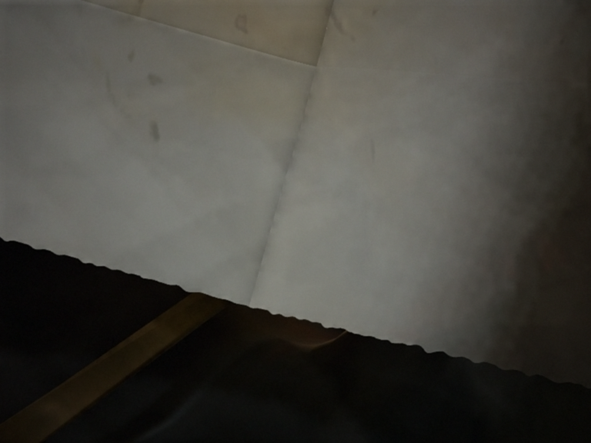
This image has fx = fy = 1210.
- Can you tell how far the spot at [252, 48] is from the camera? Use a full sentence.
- The camera sees the spot at [252, 48] at a depth of 21.6 centimeters.
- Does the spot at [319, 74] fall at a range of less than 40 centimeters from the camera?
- Yes
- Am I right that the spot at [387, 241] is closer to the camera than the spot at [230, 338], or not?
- Yes
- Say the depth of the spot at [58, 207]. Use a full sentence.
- Relative to the camera, the spot at [58, 207] sits at a depth of 20.9 centimeters.
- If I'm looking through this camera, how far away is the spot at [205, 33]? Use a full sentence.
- As far as I can tell, the spot at [205, 33] is 21.5 centimeters from the camera.
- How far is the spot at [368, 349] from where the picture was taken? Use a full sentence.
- The camera sees the spot at [368, 349] at a depth of 24.8 centimeters.
